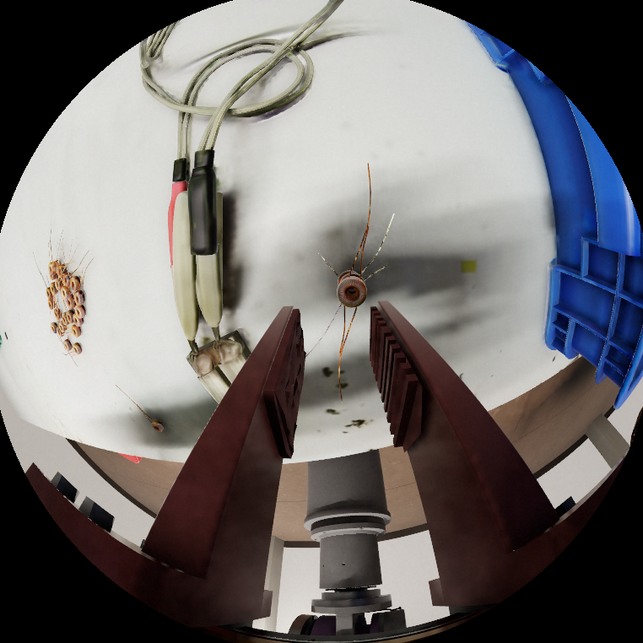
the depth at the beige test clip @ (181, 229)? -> It's 3.3 in away.
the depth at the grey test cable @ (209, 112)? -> It's 2.7 in away.
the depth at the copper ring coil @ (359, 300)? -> It's 3.8 in away.
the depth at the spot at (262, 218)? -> It's 4.3 in away.
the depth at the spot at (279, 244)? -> It's 4.5 in away.
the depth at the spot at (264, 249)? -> It's 4.5 in away.
